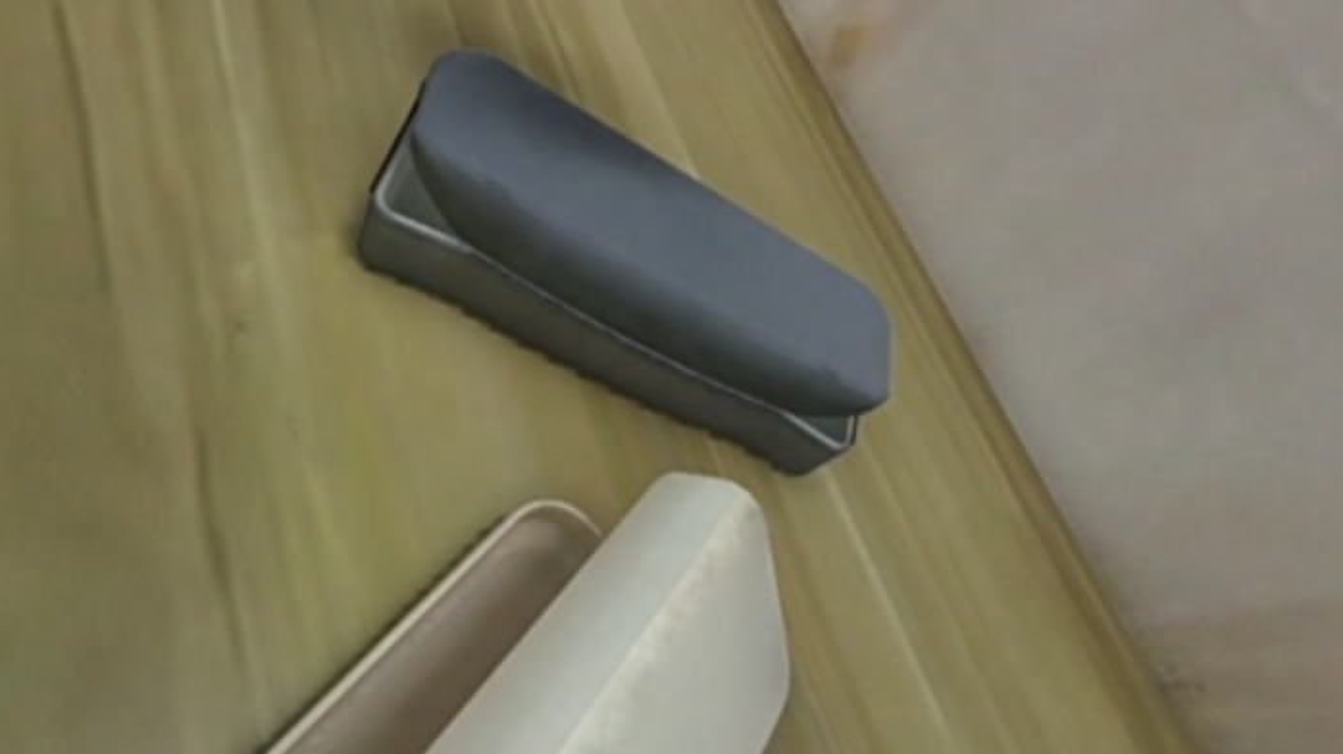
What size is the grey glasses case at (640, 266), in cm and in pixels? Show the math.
Real span: about 15.7 cm
Edges: (394, 142), (890, 392)
Span in pixels = sqrt((890 - 394)^2 + (392 - 142)^2) = 555 px
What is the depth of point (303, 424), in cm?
16.9
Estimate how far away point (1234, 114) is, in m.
0.259
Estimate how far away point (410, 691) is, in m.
0.152
